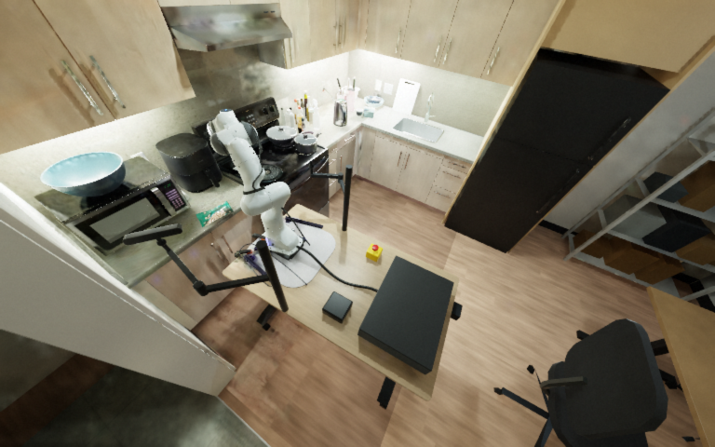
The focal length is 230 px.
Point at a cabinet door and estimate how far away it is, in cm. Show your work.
Pixel: (111, 56)
Edges: (76, 63), (167, 26)
Size in the image = √((167 - 76)² + (63 - 26)²) = 98 px
True size ≈ 40.8 cm
Distance = focal length × true size / size in the image = 230 × 40.8 / 98 = 95.8 cm
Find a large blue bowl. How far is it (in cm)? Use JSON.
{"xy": [100, 182], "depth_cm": 107.0}
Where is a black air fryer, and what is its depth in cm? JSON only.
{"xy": [196, 170], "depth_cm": 152.9}
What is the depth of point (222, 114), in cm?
110.6
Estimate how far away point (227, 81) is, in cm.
173.4
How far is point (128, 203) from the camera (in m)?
1.19
